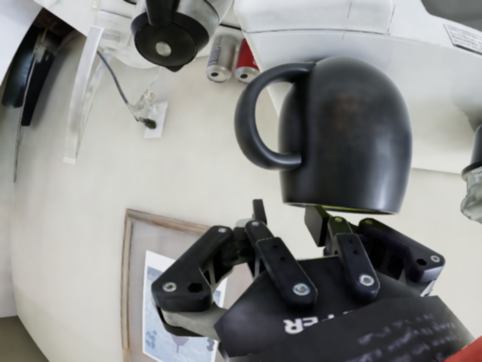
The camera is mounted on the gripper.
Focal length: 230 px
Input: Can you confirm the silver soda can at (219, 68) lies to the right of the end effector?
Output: no
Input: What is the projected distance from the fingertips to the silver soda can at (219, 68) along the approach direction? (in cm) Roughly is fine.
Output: about 39 centimeters
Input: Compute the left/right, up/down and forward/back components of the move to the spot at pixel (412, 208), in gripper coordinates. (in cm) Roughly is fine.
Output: 33 centimeters right, then 10 centimeters down, then 19 centimeters forward
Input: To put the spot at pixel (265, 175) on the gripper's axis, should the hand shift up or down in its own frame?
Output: down
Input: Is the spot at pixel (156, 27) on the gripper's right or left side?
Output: left
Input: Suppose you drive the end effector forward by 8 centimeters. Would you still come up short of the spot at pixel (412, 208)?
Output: yes
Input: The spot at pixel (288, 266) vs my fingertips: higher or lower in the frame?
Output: lower
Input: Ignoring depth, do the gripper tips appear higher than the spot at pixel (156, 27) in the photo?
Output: no
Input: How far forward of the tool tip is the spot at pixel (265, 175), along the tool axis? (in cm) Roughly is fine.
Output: about 33 centimeters
